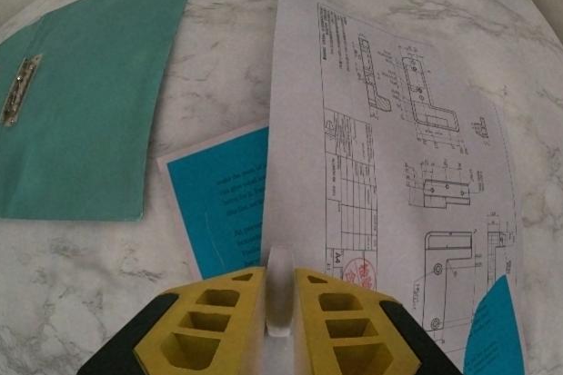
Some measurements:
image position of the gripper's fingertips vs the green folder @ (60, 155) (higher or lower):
lower
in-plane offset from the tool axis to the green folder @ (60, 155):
18.6 cm left; 2.6 cm up
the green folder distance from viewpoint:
16.3 cm
